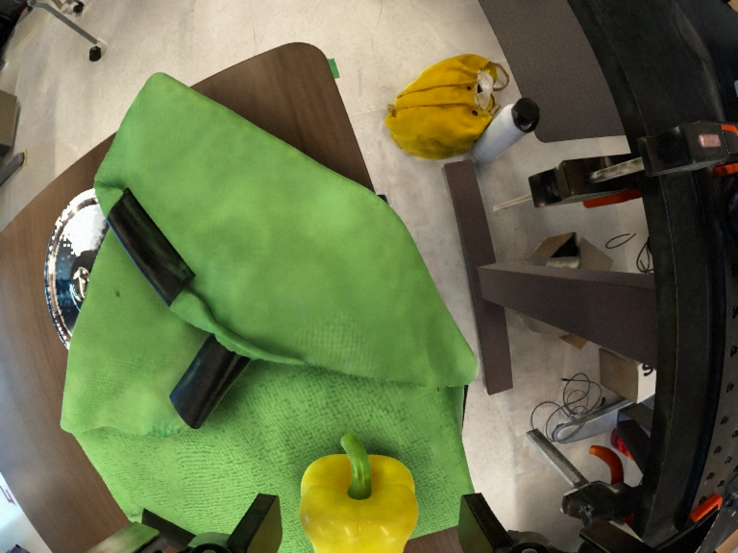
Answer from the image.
If the gripper moves 2 cm in the direction it points, is it still short of pixel (x=145, y=316), or not? (Y/N) N
If the gripper moves 4 cm in the direction it points, is it still short of pixel (x=373, y=429), or not? (Y/N) N
Compute the up-down displacement of pixel (x=145, y=316) from the gripper's pointing axis in the gripper's own frame. 7.4 cm up
What translation, sideways and vertical only, points the jaws at pixel (x=373, y=429)? 0.2 cm to the right, 2.7 cm up
